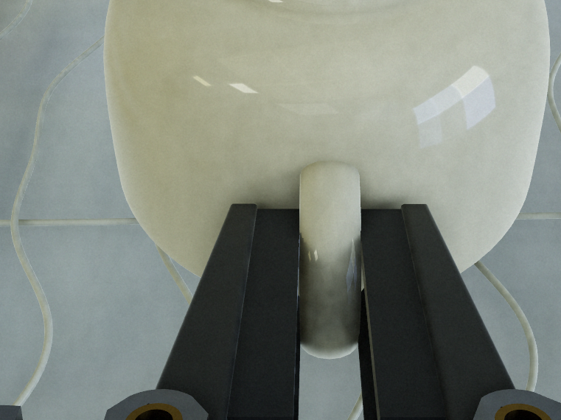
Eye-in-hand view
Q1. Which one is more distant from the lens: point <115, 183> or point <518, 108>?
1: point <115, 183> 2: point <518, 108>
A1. 1: point <115, 183>

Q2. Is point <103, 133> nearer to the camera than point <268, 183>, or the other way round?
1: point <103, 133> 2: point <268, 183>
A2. 2: point <268, 183>

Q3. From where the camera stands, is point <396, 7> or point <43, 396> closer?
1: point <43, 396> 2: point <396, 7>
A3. 2: point <396, 7>

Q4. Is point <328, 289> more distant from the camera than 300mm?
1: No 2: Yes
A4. 1: No

